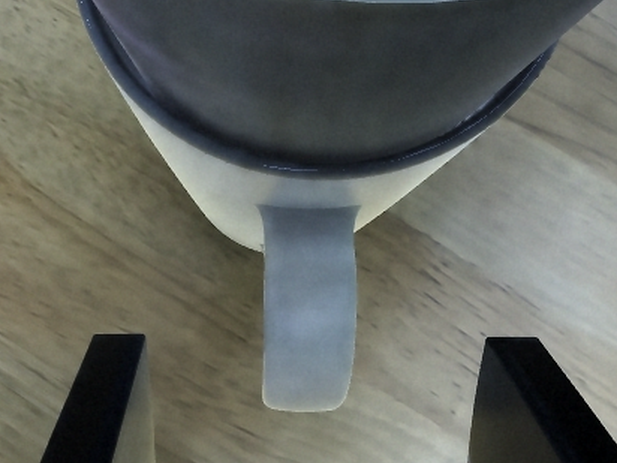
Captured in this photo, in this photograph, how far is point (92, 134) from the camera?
23.9 cm

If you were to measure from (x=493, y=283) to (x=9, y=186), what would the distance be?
0.538ft

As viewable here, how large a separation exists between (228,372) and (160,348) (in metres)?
0.02

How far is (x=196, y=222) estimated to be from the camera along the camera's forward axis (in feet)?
0.77

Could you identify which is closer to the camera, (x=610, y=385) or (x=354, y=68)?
(x=354, y=68)

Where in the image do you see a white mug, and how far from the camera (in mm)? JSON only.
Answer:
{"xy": [318, 327], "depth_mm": 128}

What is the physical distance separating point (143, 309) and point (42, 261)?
3.7 centimetres

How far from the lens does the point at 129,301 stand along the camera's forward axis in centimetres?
22.9

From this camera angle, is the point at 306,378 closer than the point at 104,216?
Yes

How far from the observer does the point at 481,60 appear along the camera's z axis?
0.251 feet

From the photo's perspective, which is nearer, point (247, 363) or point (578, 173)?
point (247, 363)

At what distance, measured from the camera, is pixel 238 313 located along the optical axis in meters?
0.23

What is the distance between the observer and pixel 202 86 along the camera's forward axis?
0.09 meters

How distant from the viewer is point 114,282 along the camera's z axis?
0.23 m

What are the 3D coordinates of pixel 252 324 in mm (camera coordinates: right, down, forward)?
(-18, 30, 231)

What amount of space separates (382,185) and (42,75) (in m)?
0.17

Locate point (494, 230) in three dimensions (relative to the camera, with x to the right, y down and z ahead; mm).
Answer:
(62, -1, 244)

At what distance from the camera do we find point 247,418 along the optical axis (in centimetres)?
22.5
